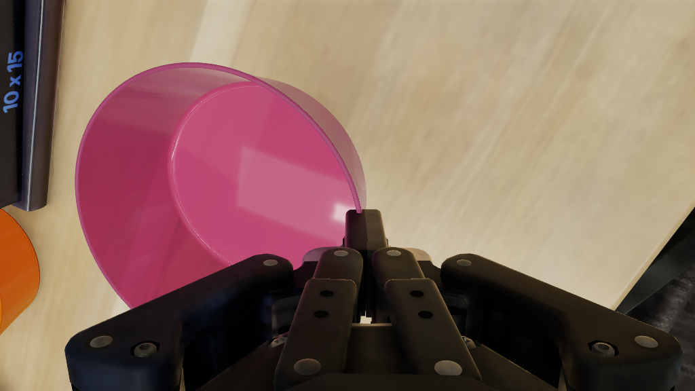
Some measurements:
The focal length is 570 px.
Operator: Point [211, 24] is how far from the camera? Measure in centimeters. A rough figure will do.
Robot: It's 34 centimeters away.
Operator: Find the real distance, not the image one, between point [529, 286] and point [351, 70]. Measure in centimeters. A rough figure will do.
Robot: It comes to 21 centimeters.
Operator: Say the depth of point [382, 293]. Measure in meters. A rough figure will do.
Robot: Looks like 0.14 meters.
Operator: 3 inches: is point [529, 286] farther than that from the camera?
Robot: Yes.
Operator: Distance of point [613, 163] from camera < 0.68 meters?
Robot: Yes.
